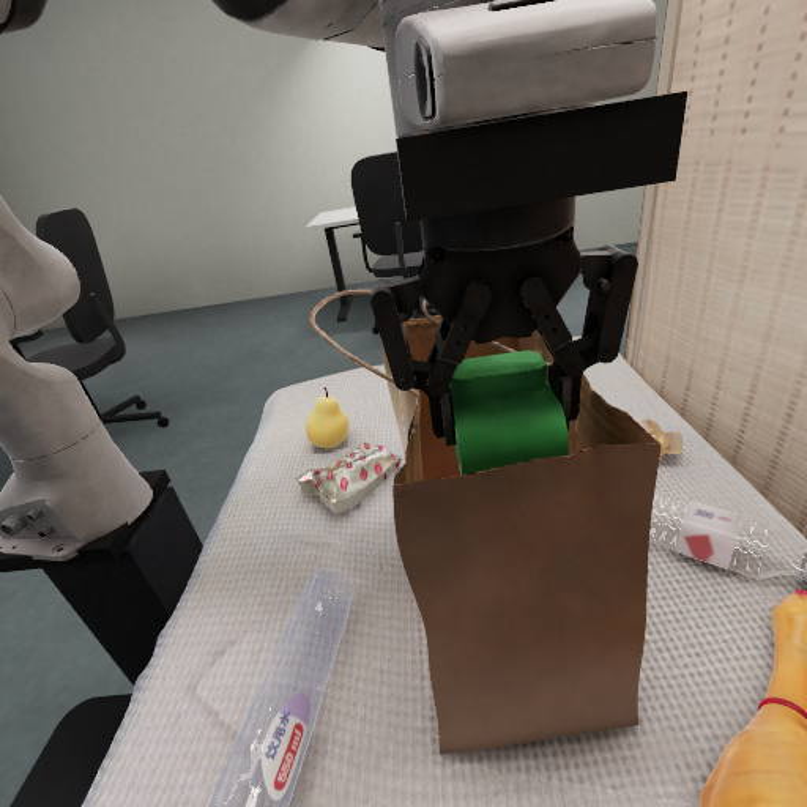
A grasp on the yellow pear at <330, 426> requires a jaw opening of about 7 cm.
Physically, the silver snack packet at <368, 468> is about 14 cm in length.
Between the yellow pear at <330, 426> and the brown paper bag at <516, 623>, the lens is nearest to the brown paper bag.
